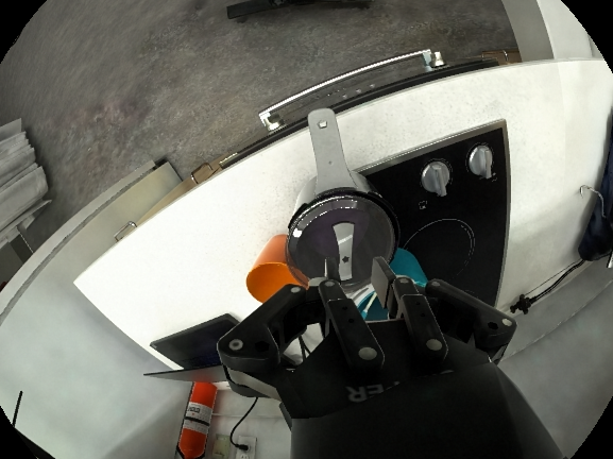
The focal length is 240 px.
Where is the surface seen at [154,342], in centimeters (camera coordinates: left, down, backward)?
(41.9, 31.0, -51.8)

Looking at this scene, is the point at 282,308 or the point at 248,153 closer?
the point at 282,308

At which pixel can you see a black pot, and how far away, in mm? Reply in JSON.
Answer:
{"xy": [331, 159], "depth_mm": 197}

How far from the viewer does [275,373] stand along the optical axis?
7.7cm

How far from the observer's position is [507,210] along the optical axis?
29.4 cm

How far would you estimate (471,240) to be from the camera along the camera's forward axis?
1.068ft

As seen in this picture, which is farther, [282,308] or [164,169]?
[164,169]

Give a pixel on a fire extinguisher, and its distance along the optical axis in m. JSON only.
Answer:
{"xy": [206, 395], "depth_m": 0.624}

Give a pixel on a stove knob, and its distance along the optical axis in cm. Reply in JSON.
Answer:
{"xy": [480, 164], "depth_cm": 25.0}

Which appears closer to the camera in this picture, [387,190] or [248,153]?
[387,190]

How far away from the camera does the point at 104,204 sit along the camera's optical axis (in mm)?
688

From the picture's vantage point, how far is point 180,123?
1.037 metres

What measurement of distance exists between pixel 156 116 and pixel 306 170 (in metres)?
1.198

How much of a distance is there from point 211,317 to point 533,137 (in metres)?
0.666

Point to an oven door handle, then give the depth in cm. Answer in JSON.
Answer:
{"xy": [289, 100], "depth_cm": 48.9}

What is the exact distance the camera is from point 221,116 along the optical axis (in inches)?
40.52

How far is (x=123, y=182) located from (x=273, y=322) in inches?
41.89

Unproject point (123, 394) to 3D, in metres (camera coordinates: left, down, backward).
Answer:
(0.570, 0.512, -0.465)

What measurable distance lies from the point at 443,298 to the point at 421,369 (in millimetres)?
55

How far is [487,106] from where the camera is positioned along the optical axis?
22.1 centimetres

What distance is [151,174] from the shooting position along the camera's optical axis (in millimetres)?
975
